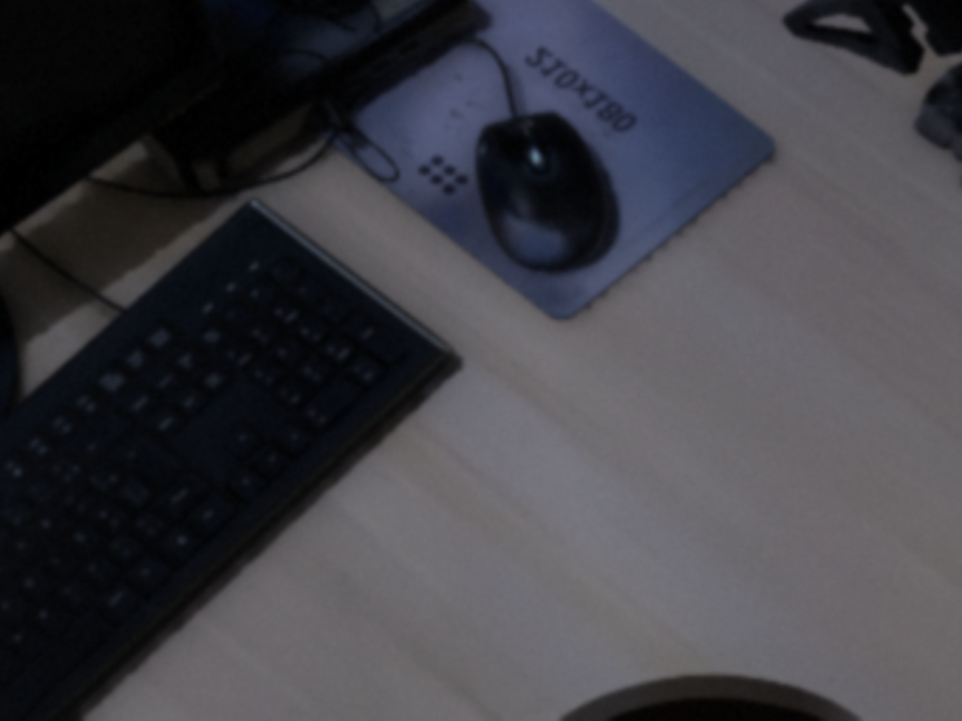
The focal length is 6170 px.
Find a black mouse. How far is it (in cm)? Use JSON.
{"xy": [550, 156], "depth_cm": 346.1}
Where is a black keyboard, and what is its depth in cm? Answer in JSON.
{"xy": [142, 516], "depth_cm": 332.4}
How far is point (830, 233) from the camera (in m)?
3.478
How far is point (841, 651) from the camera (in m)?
3.305
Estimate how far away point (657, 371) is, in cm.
341.4
